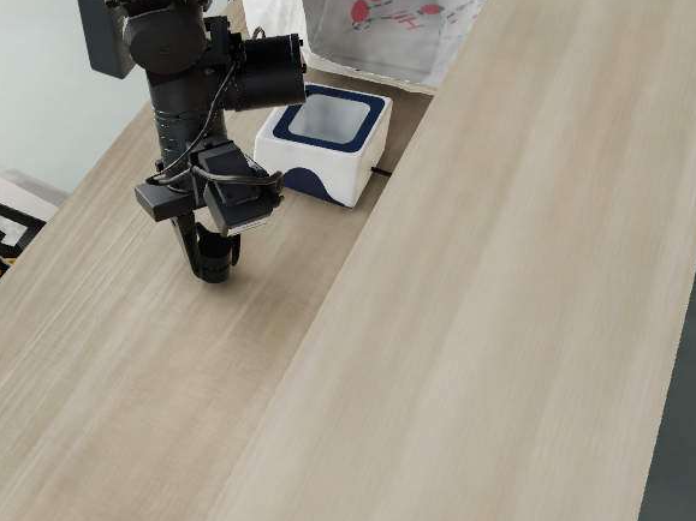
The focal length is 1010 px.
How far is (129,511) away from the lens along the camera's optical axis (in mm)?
768

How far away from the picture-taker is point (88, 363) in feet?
2.788

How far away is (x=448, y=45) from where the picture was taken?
45.64 inches

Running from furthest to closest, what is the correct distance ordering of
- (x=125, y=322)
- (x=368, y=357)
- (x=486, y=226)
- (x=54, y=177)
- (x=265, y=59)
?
(x=54, y=177) → (x=125, y=322) → (x=265, y=59) → (x=486, y=226) → (x=368, y=357)

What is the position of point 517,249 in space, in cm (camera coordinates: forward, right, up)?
(62.2, 10.3, 0.7)

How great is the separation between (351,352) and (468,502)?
10.5 cm

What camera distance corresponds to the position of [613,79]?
0.736 meters

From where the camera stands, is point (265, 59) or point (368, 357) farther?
point (265, 59)

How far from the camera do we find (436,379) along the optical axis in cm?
55.6

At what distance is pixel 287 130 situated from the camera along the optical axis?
969mm

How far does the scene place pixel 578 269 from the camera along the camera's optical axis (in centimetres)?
61.6

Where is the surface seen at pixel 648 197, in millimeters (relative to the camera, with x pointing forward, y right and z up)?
(661, 193, 41)

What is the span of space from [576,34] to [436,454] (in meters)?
0.382

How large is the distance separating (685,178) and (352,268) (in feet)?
0.781

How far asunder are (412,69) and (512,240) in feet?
1.801

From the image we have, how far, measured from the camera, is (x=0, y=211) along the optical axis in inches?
64.59

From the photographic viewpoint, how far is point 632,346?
582 millimetres

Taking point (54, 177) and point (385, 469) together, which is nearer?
point (385, 469)

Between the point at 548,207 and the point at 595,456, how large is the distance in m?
0.178

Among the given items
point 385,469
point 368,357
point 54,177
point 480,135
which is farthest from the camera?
point 54,177

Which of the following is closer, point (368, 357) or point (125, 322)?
point (368, 357)

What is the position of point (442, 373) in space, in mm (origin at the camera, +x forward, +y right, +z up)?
(558, 52, -62)

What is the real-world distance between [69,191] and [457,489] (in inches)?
62.57
